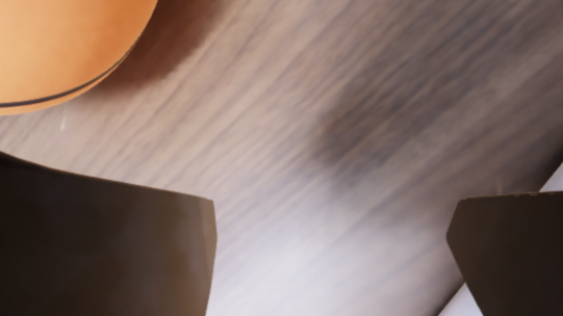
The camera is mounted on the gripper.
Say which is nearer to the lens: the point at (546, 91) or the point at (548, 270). the point at (548, 270)
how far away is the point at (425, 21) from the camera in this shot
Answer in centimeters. Looks like 14.2cm.
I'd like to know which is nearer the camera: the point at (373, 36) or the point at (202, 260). the point at (202, 260)
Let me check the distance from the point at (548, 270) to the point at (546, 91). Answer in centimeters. 9.2cm or so.
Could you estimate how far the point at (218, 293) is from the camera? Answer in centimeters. About 15.0cm.
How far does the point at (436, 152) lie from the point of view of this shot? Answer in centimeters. Roughly 13.9cm.
